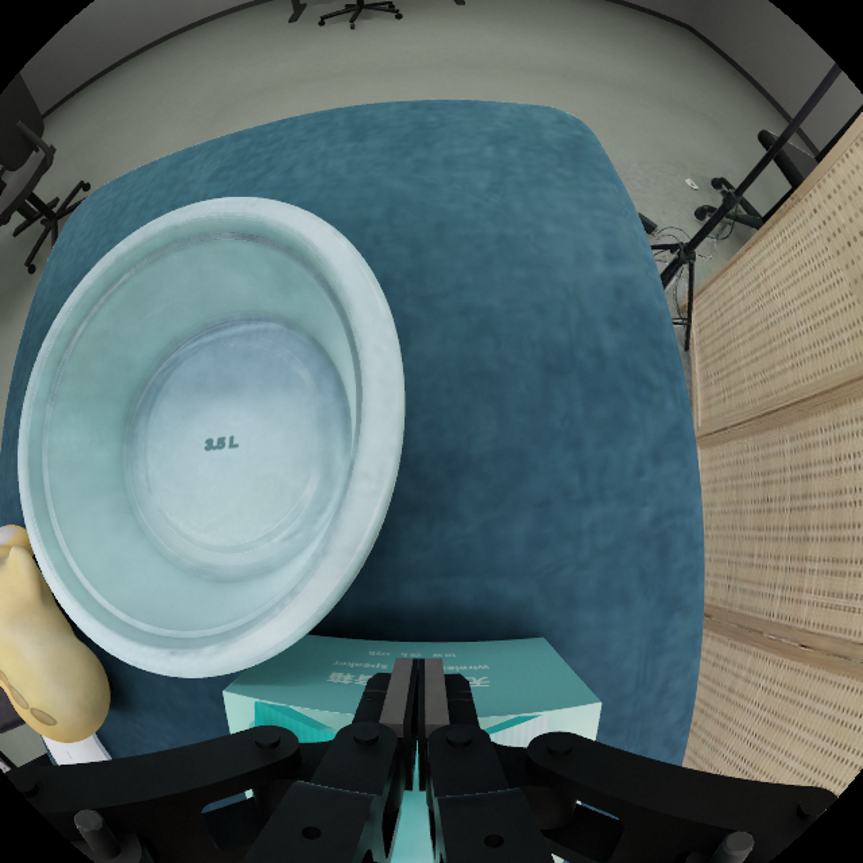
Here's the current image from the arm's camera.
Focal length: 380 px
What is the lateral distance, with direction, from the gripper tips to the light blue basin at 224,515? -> 13.2 cm to the left
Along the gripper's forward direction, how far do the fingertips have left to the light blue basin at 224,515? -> around 12.4 cm
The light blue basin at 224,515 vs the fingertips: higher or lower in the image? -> higher
